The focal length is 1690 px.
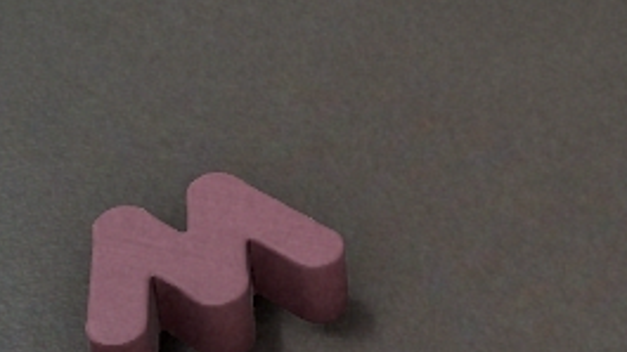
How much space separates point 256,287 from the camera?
22.4cm

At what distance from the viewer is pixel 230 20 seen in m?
0.272

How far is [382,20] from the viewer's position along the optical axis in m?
0.269

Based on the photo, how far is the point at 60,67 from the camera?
0.870ft

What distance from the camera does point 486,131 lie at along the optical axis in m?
0.247

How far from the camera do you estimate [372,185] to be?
24.0 centimetres

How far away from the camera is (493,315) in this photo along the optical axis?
220 mm

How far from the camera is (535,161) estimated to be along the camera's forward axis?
24.2 centimetres

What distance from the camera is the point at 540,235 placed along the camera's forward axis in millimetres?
230
